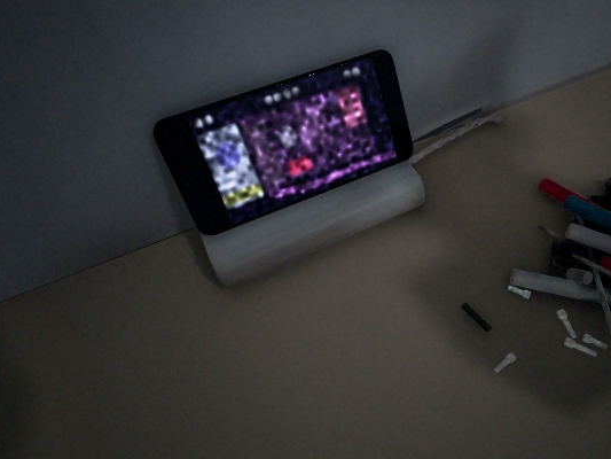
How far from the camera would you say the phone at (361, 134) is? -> 0.290 m.
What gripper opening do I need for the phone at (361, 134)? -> The phone at (361, 134): about 0.073 m.
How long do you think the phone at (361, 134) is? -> I'd put the phone at (361, 134) at 0.153 m.
